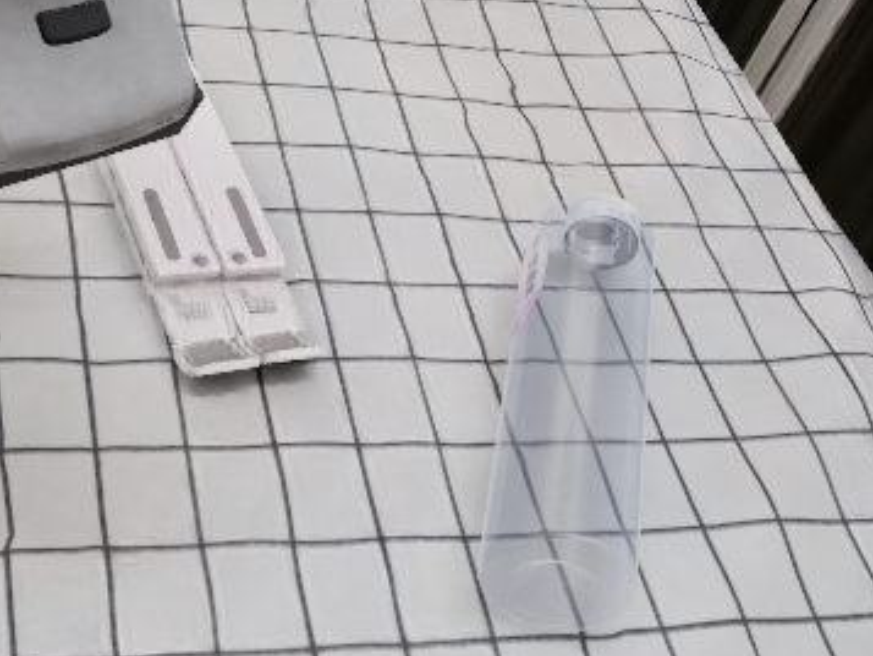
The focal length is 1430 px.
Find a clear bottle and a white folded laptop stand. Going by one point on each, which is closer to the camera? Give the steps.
Clear bottle: at (568, 561), depth ~ 54.1 cm
White folded laptop stand: at (226, 272), depth ~ 65.3 cm
Depths: 54.1 < 65.3
Closer: clear bottle
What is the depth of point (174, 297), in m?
0.64
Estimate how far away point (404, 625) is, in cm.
56.7
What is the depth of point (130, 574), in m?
0.55
